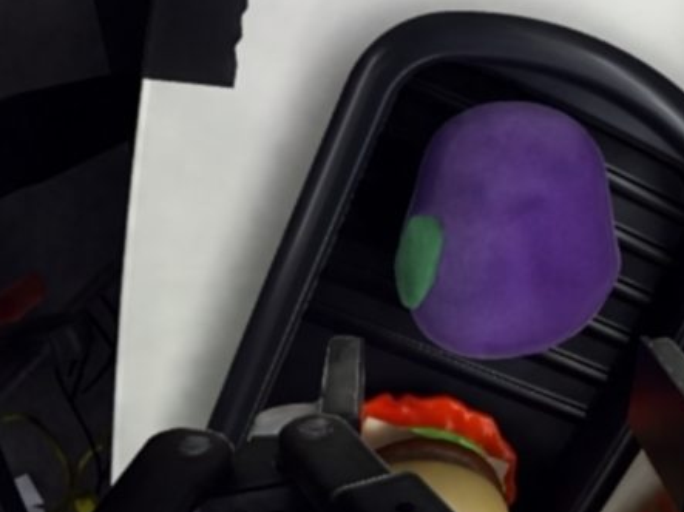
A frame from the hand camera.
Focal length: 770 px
Operator: Does the purple eggplant plushie located at (538, 244) measure wider than 4 cm across? Write 1 for yes and 0 for no.
Robot: 1
Operator: Depth of the purple eggplant plushie located at (538, 244) from the viewer in cm? Roughly is fine.
Robot: 21 cm
